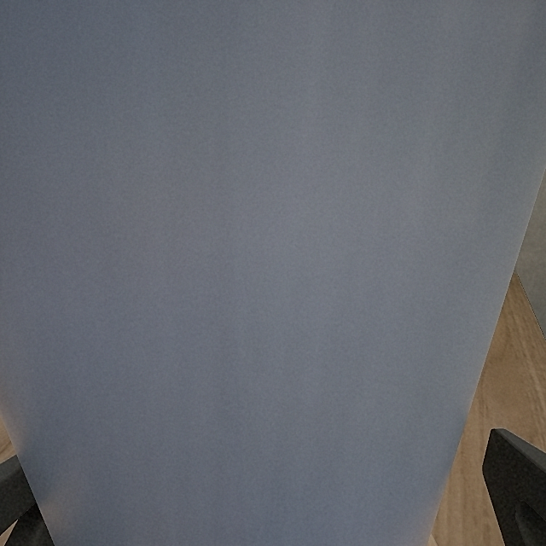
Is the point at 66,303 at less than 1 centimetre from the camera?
No.
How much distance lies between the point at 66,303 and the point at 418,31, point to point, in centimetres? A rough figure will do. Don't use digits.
Three centimetres.
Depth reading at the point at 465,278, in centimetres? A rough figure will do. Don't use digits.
Four centimetres.
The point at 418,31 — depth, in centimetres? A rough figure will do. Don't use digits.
Three centimetres.
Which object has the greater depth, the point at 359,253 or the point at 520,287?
The point at 520,287.
